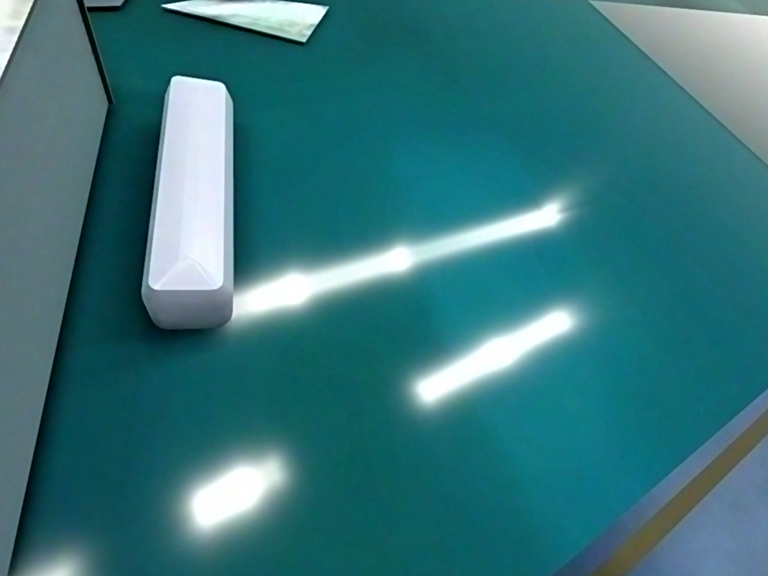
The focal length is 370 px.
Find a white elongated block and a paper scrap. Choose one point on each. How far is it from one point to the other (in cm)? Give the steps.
White elongated block: at (180, 215), depth ≈ 11.3 cm
Paper scrap: at (280, 20), depth ≈ 22.1 cm
Difference across the image ≈ 13.6 cm
Depth difference = 22.1 − 11.3 = 10.8 cm
Straight-line distance = √(difference across the image² + depth difference²) = √(13.6² + 10.8²) = 17.4 cm
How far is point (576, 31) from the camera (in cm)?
34.3
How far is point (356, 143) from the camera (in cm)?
19.0
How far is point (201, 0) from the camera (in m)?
0.210
